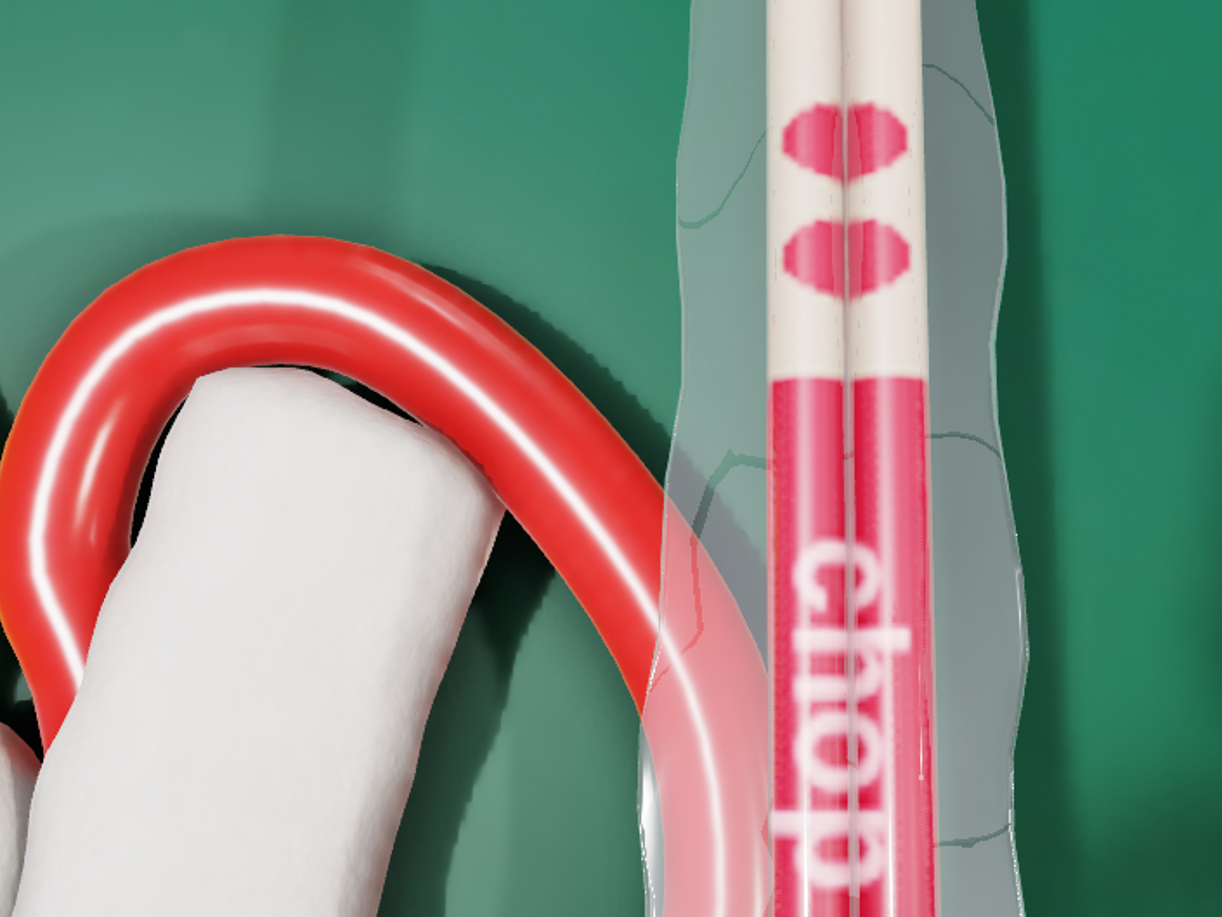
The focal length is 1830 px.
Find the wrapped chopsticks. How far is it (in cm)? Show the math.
Position in the image: (825, 763)
Opposite edges: (664, 488), (1008, 488)
Size in the image = 1008 - 664 = 344 px
Actual size ≈ 1.9 cm
Depth = focal length · actual size / size in the image = 1830 · 1.9 / 344 = 10.1 cm
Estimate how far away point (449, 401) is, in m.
0.13
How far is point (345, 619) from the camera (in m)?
0.12
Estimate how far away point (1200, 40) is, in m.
0.15
